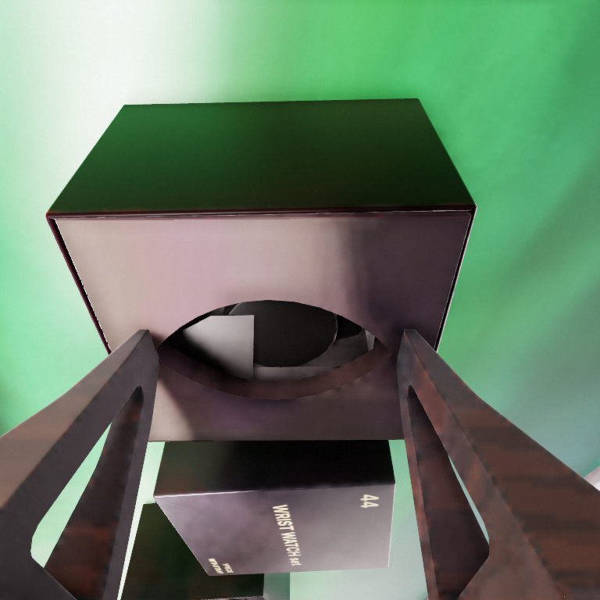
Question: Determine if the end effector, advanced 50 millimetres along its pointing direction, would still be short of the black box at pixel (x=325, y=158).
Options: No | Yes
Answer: No

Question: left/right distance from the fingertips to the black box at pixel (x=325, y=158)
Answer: Right: 13 millimetres.

